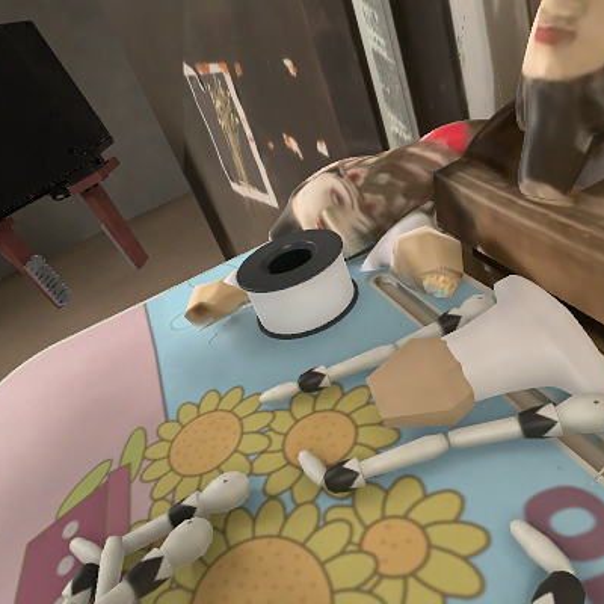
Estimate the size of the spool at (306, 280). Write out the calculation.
Physical span ~ 7.7 cm
Edges: (253, 306), (345, 262)
Span in pixels = sqrt((345 - 253)**2 + (306 - 262)**2) = 102 px
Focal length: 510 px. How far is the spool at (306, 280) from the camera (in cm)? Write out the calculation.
Depth = focal length * physical span / span in pixels = 510 * 7.7 / 102 = 38.5 cm
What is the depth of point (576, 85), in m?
0.271
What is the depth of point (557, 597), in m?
0.171
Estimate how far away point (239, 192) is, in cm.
86.5
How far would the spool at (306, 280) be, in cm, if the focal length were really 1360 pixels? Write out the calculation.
Depth = focal length * physical span / span in pixels = 1360 * 7.7 / 102 = 102.7 cm
